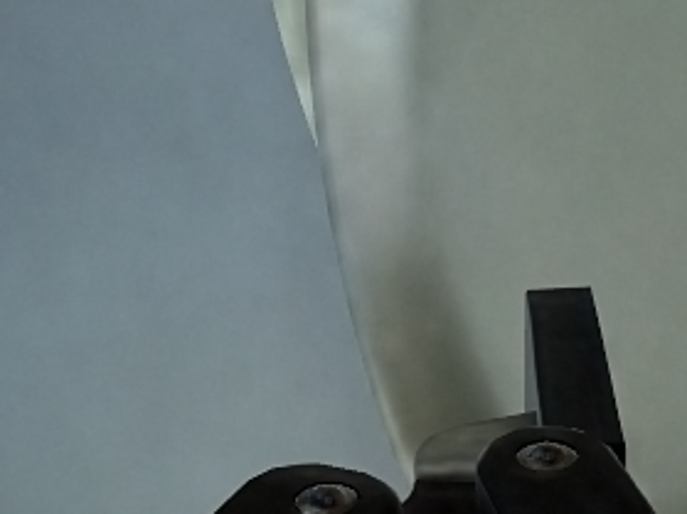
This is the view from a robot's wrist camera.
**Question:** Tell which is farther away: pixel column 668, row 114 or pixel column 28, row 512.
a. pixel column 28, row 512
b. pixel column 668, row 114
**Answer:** a

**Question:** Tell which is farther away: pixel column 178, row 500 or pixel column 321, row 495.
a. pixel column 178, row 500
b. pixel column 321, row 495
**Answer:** a

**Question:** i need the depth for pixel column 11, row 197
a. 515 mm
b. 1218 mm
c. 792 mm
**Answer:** a

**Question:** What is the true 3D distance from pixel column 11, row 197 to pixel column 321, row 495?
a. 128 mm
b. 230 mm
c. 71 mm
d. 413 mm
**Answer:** d

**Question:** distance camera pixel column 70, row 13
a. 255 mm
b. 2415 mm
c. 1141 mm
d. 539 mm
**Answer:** d

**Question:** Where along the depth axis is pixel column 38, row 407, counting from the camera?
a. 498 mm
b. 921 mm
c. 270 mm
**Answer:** a

